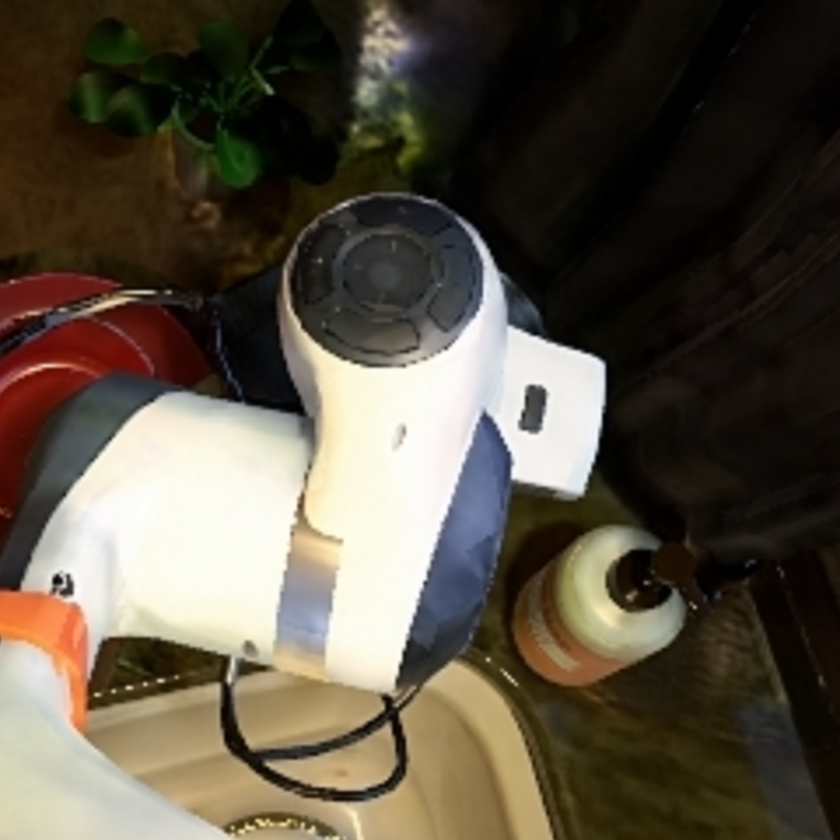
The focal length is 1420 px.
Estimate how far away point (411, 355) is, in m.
0.482
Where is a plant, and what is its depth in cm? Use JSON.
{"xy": [215, 145], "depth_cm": 84.1}
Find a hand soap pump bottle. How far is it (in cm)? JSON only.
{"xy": [575, 624], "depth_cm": 70.4}
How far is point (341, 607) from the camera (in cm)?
49.8
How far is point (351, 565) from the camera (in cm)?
49.5
